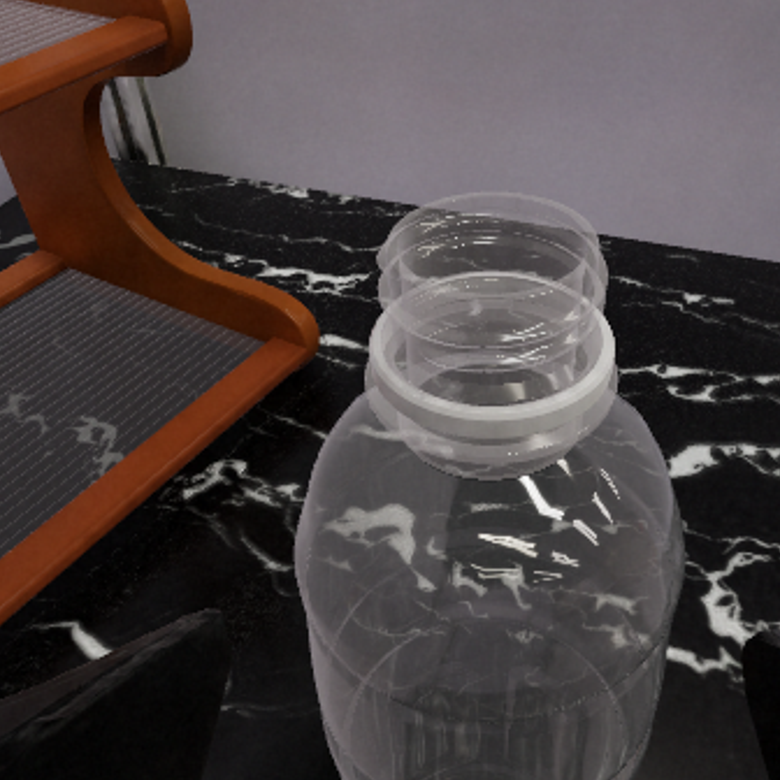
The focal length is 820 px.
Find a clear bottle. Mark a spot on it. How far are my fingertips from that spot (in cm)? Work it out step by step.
Where the fingertips would meet: pixel (480, 610), depth ~ 13.6 cm
Clear bottle: pixel (484, 762), depth ~ 12.1 cm
Forward = object depth - fingertip depth = 12.1 - 13.6 = -1.5 cm
Right of the fingertips ~ 0.0 cm
Down from the fingertips ~ 2.0 cm
Straight-line distance = sqrt(forward**2 + right**2 + down**2) = sqrt((-1.5)**2 + 0.0**2 + 2.0**2) = 2.5 cm
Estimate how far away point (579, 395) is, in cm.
9.7
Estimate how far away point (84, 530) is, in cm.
31.7
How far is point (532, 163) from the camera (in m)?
0.55
